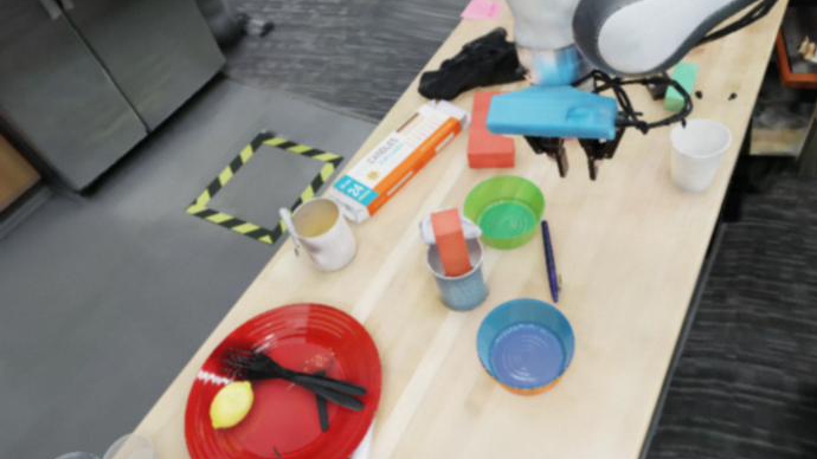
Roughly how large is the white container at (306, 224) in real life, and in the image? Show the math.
True size ≈ 11.2 cm
Edge pixels: (307, 201), (335, 270)
Apparent size = √((335 − 307)² + (270 − 201)²) = 74 px
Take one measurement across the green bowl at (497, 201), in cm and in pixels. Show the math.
True size ≈ 11.8 cm
Edge pixels: (464, 212), (543, 212)
Apparent size = 543 − 464 = 79 px
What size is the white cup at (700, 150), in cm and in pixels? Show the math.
True size ≈ 10.6 cm
Edge pixels: (700, 119), (700, 191)
Apparent size = 191 − 119 = 72 px
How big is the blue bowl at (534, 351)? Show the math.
True size ≈ 11.6 cm
Edge pixels: (492, 310), (558, 376)
Apparent size = √((558 − 492)² + (376 − 310)²) = 93 px
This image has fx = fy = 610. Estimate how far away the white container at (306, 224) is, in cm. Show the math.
Distance from the camera = focal length × true size / apparent size = 610 × 11.2 / 74 = 92.3 cm
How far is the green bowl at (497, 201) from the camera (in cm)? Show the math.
Distance from the camera = focal length × true size / apparent size = 610 × 11.8 / 79 = 91.1 cm
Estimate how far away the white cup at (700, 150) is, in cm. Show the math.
Distance from the camera = focal length × true size / apparent size = 610 × 10.6 / 72 = 89.8 cm
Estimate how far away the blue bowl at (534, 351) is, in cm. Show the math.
Distance from the camera = focal length × true size / apparent size = 610 × 11.6 / 93 = 76.1 cm
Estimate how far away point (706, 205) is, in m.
0.899
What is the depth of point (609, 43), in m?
0.504
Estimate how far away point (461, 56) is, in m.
1.173
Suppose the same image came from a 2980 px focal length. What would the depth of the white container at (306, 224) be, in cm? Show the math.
Distance from the camera = focal length × true size / apparent size = 2980 × 11.2 / 74 = 451.0 cm
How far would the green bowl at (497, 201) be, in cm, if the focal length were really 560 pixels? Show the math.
Distance from the camera = focal length × true size / apparent size = 560 × 11.8 / 79 = 83.6 cm
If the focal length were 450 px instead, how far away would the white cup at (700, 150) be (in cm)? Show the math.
Distance from the camera = focal length × true size / apparent size = 450 × 10.6 / 72 = 66.2 cm
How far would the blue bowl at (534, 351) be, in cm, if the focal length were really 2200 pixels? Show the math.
Distance from the camera = focal length × true size / apparent size = 2200 × 11.6 / 93 = 274.4 cm
